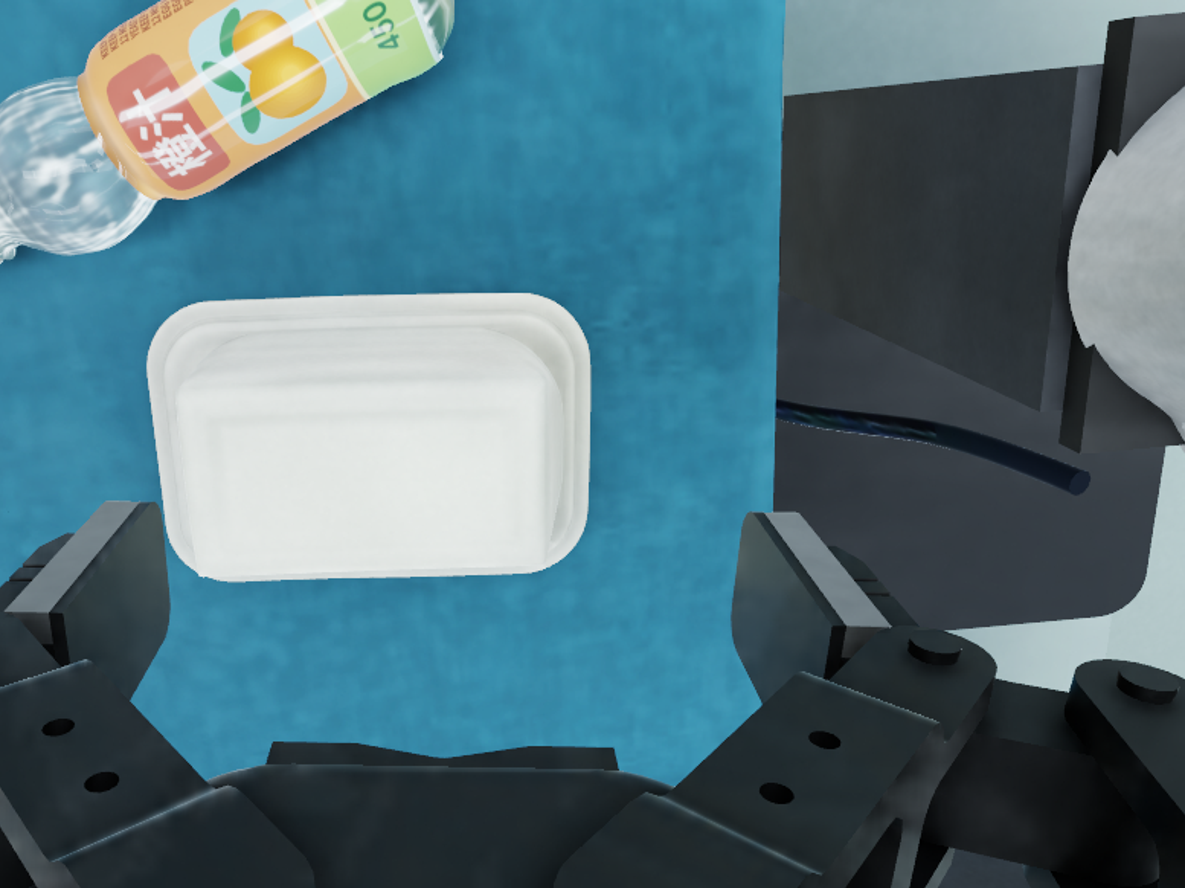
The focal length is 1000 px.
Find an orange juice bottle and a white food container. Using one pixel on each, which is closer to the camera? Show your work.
Orange juice bottle: at (67, 156), depth ≈ 33.8 cm
White food container: at (333, 409), depth ≈ 37.8 cm
Depths: 33.8 < 37.8
Closer: orange juice bottle
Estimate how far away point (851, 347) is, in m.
1.042
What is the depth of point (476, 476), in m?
0.389
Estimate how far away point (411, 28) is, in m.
0.329
